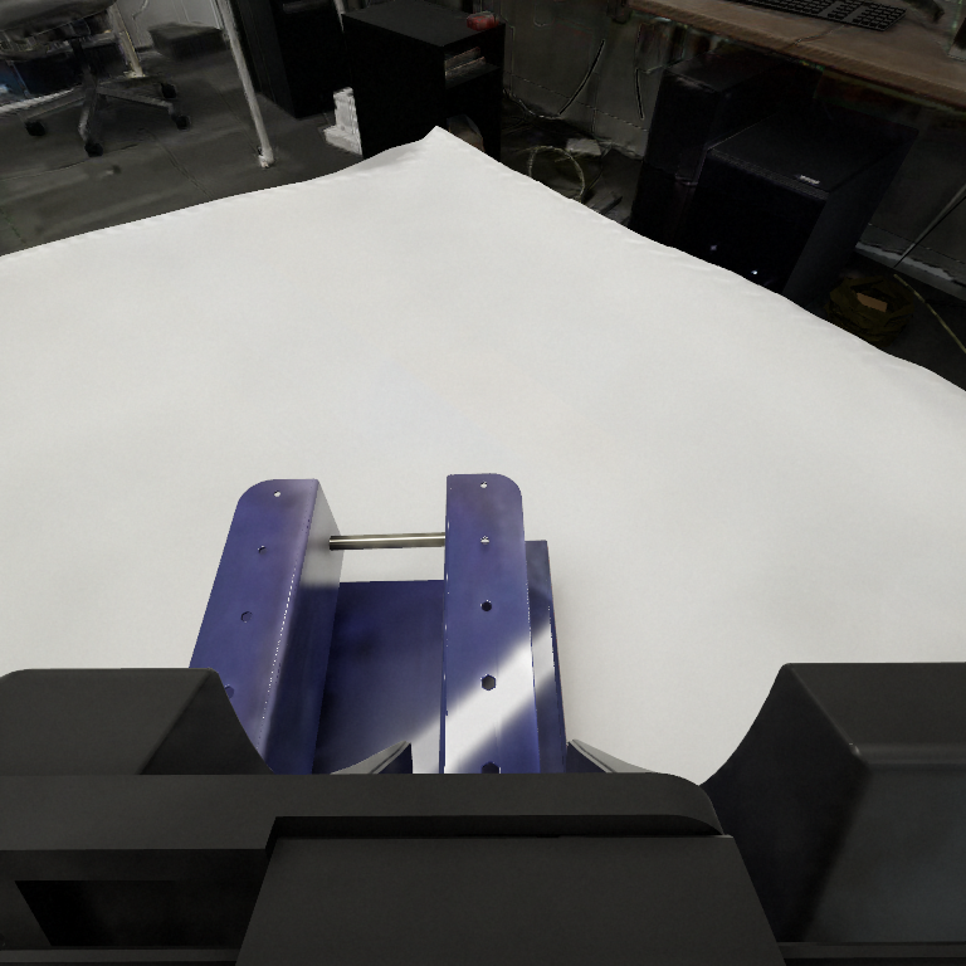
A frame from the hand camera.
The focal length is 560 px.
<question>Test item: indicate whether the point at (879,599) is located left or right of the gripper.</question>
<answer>With the gripper as reference, the point at (879,599) sits to the right.</answer>
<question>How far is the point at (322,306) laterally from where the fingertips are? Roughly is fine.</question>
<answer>Compared with the fingertips, the point at (322,306) sits off to the side by 11cm to the left.</answer>
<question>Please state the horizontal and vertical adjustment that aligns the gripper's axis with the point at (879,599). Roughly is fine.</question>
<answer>Aligning the claw with the point at (879,599) in gripper coordinates takes 17cm to the right and 2cm down.</answer>
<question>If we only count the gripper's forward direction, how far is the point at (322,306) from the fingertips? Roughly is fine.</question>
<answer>Only counting the approach direction, the point at (322,306) is forward of the fingertip plane by 28cm.</answer>
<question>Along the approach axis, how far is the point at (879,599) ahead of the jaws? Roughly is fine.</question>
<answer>Moving straight along its axis, the tool tip reaches the level of the point at (879,599) after 10cm.</answer>
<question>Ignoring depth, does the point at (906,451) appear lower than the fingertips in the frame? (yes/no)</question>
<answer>No.</answer>
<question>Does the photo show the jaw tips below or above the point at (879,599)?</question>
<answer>In the photo, the jaw tips are below the point at (879,599).</answer>
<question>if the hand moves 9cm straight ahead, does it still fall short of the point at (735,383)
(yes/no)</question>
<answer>Yes.</answer>
